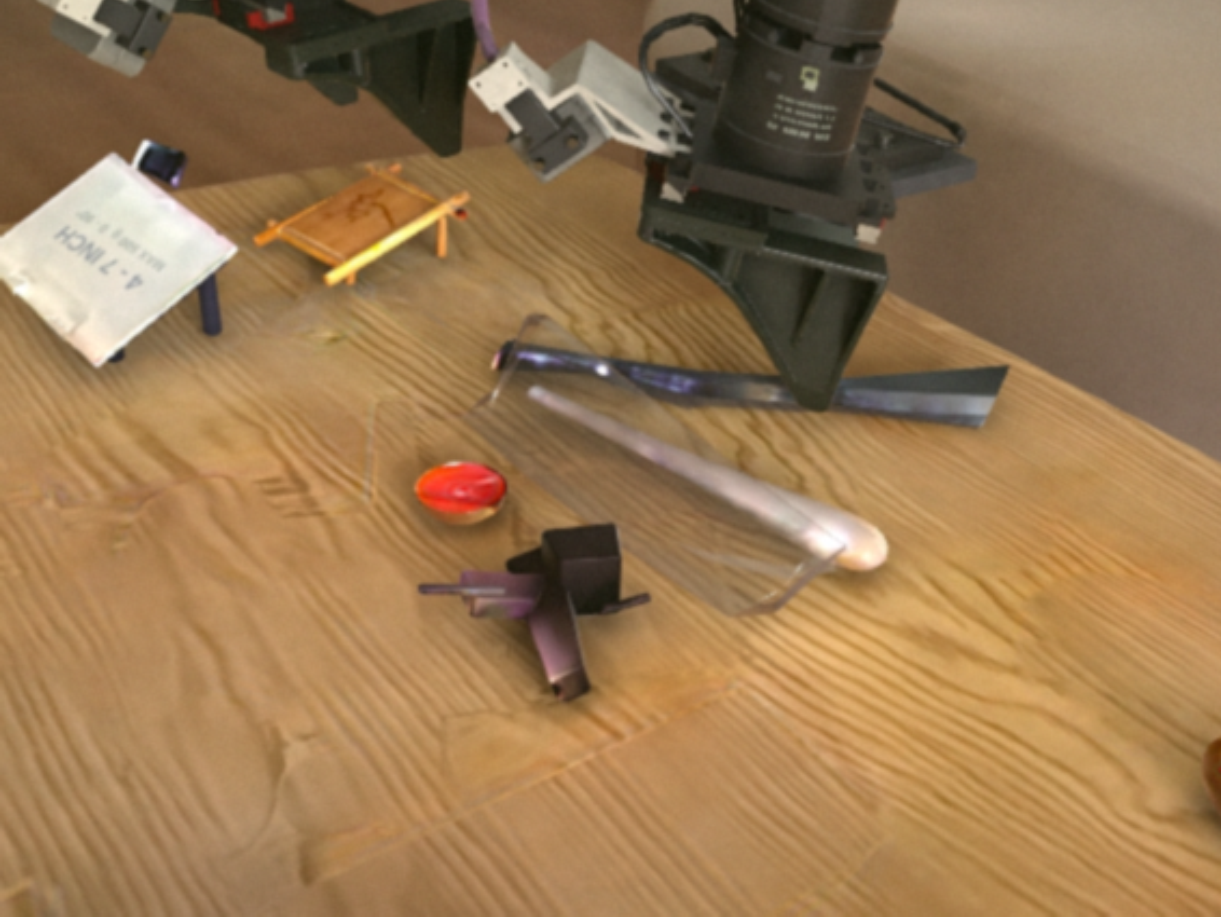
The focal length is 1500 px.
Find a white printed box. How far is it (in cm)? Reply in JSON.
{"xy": [63, 264], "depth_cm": 66.8}
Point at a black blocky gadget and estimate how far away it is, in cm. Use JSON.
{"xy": [583, 562], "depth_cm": 51.5}
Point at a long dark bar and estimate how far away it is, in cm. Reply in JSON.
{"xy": [868, 395], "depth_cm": 66.1}
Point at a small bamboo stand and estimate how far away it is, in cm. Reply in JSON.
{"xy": [339, 238], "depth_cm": 75.0}
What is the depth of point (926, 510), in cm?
60.1
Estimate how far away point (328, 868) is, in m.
0.427
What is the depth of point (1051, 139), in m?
1.062
